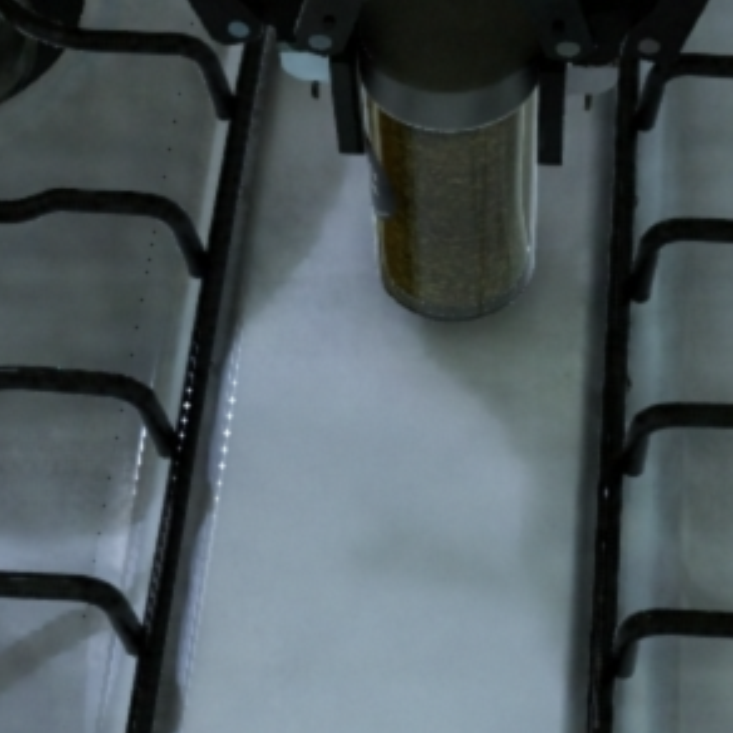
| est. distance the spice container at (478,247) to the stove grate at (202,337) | 8.6 cm |
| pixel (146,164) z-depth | 65.2 cm |
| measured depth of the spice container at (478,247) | 54.1 cm |
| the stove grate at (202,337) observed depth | 58.2 cm |
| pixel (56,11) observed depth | 76.4 cm |
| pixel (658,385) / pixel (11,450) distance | 18.0 cm |
